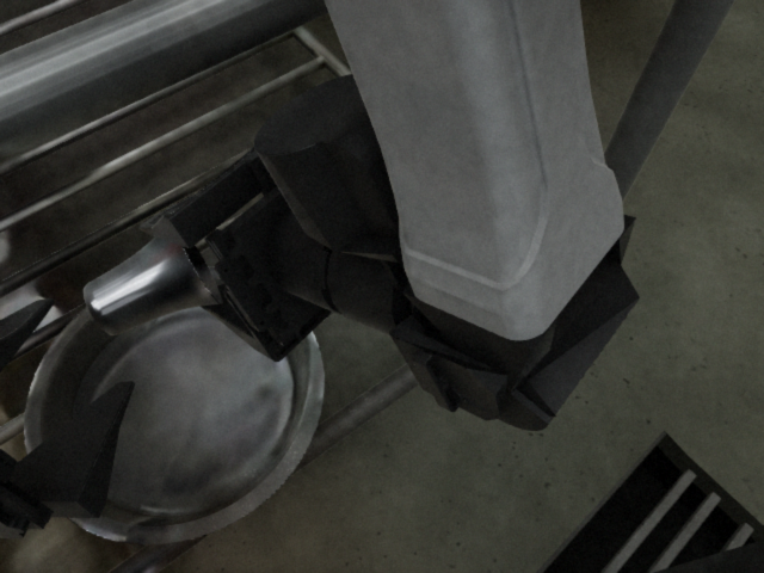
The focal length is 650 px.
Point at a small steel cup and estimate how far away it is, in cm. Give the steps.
Position in the image: (115, 301)
Edges: (84, 300), (207, 265)
Apparent size = √((207 - 84)² + (300 - 265)²) = 128 px
Real size ≈ 8.3 cm
Depth = focal length × real size / apparent size = 650 × 8.3 / 128 = 42.1 cm
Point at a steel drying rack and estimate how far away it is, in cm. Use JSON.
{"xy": [119, 56], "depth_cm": 19.1}
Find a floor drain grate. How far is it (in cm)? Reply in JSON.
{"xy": [633, 542], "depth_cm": 68.9}
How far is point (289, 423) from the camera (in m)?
0.612
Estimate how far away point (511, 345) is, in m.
0.212
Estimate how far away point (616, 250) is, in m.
0.235
